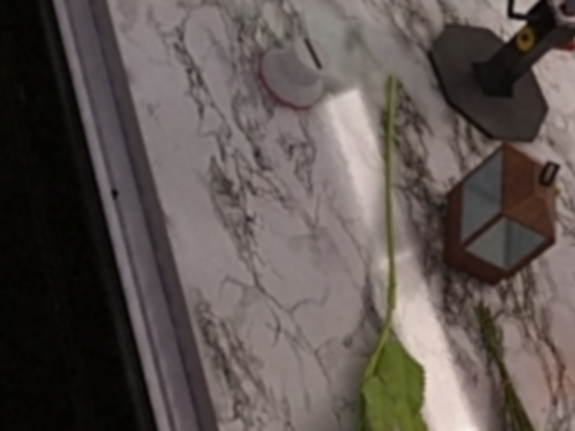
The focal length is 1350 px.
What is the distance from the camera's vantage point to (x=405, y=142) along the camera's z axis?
135.2 cm

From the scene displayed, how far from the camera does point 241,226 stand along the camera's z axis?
1.18 m

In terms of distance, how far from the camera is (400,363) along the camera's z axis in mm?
1166

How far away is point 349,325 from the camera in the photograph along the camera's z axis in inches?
46.78

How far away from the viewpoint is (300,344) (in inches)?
45.23

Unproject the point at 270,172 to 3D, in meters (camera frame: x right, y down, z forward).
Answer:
(-0.015, -0.039, 1.235)

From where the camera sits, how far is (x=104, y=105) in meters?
1.20

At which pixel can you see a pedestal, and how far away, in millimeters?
(489, 88), 1444 millimeters

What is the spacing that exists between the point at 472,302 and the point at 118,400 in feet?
1.15

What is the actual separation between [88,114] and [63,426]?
801mm

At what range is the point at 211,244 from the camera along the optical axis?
1156 mm

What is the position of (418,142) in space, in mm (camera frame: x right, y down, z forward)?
(132, -74, 1362)

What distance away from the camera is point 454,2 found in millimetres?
1520

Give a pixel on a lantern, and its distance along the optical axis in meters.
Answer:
(507, 190), 1.237 meters
